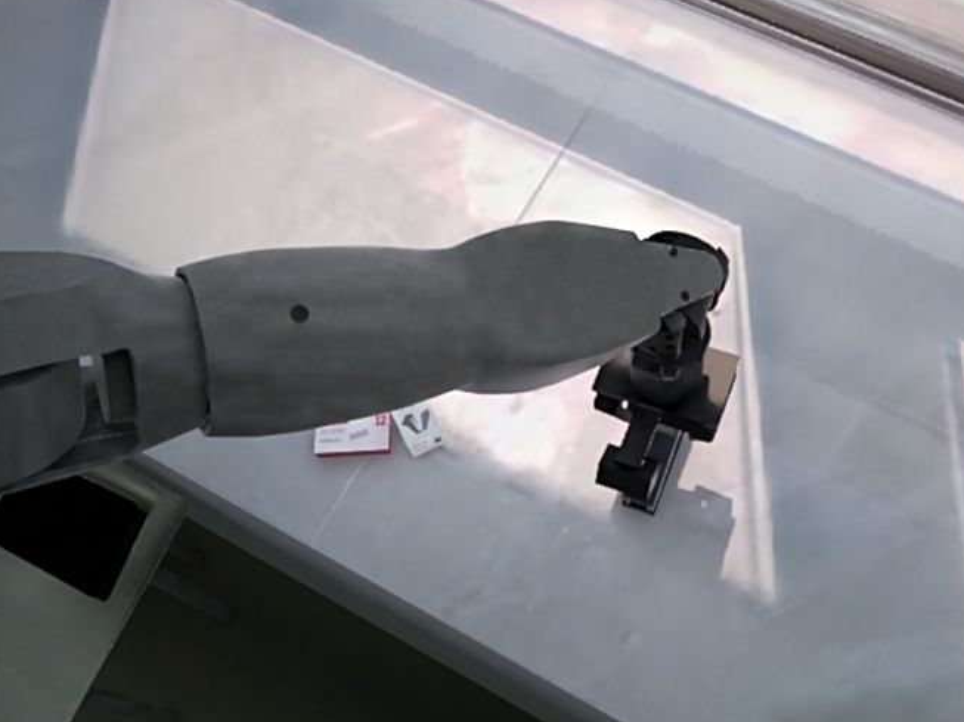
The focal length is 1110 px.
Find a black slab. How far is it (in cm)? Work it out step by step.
Position in the image: (87, 545)
Endpoints: (41, 570), (87, 478)
Span in pixels = √((87 - 41)² + (570 - 478)²) = 103 px
Physical span ≈ 11.3 cm
Depth = focal length × physical span / span in pixels = 1110 × 11.3 / 103 = 121.8 cm
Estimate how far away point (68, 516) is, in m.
1.282
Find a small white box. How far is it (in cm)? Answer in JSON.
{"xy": [409, 423], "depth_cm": 100.7}
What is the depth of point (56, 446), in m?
0.562
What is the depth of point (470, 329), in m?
0.650
